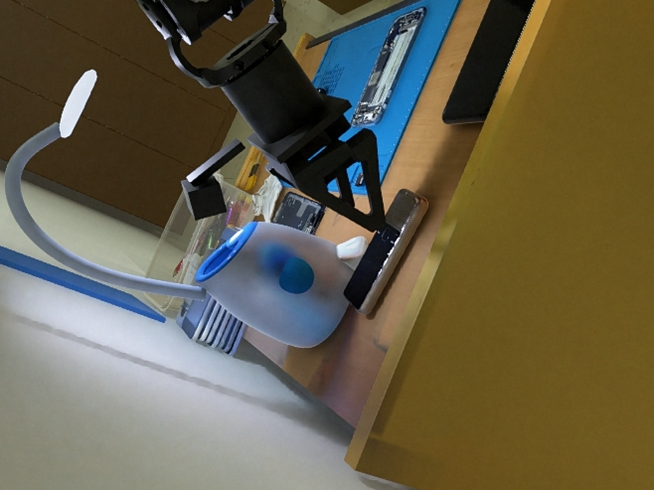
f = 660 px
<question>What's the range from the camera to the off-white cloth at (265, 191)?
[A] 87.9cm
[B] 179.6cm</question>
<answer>A</answer>
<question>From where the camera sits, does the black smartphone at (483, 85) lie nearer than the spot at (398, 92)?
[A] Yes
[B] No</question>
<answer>A</answer>
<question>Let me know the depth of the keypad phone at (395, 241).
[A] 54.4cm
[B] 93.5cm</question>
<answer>A</answer>
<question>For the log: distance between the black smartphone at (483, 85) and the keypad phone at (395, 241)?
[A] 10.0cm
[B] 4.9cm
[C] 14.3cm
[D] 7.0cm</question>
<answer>C</answer>
